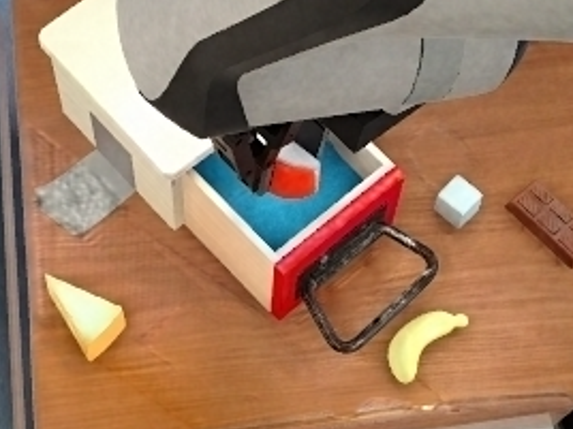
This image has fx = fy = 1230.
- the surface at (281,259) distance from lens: 80.3 centimetres
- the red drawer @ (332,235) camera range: 81.4 centimetres
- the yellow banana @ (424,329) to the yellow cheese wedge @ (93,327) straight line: 22.7 centimetres
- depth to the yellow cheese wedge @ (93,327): 83.0 centimetres
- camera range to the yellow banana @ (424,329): 85.4 centimetres
